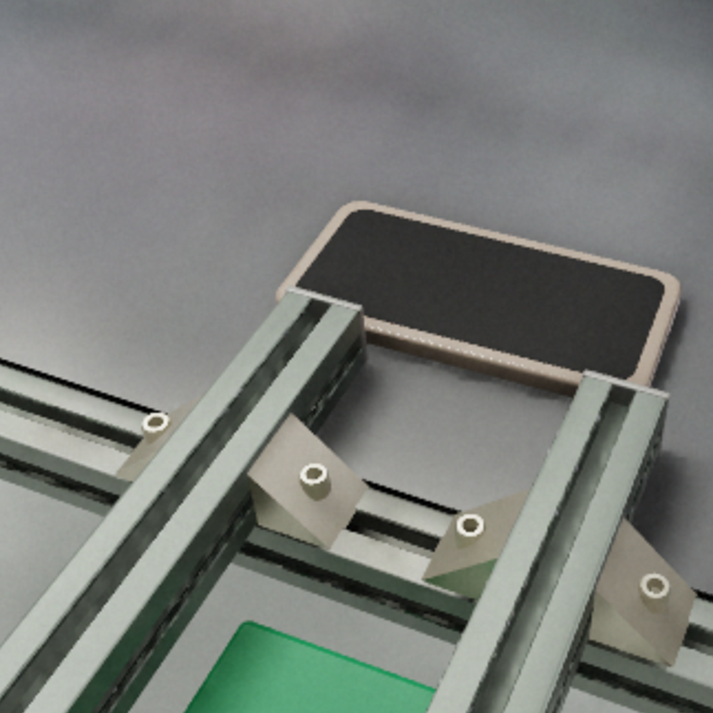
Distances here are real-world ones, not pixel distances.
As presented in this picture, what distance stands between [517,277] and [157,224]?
160 millimetres

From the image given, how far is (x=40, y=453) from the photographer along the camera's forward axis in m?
0.407

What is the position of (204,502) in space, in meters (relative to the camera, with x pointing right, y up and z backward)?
(-0.045, -0.044, -0.346)

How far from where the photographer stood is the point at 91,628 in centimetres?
31.8

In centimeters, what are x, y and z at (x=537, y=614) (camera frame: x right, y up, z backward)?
(5.3, -7.5, -31.7)

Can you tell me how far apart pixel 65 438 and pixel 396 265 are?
13.9 centimetres

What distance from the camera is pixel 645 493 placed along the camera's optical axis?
366mm

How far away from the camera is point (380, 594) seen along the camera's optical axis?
0.377 meters

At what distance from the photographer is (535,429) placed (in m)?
0.390

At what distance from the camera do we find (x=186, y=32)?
611 mm

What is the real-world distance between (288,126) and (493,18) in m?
0.149

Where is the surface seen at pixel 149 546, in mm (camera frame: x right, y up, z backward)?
(-59, -55, -337)

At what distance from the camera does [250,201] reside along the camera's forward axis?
1.634 feet

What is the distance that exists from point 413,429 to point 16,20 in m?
0.372

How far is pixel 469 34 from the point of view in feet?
1.955

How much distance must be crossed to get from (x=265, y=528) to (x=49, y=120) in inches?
10.79

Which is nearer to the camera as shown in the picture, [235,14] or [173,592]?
[173,592]

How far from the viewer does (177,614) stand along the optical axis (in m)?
0.341

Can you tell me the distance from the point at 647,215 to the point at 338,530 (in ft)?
0.681
